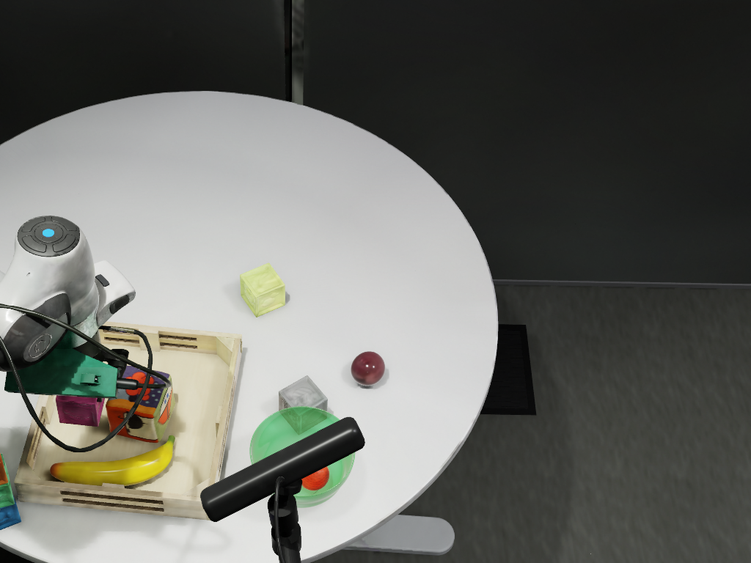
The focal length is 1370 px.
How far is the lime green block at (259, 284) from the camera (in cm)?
225.3
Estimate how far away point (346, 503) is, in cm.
201.0
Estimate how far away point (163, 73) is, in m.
2.705
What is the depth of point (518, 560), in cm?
279.6
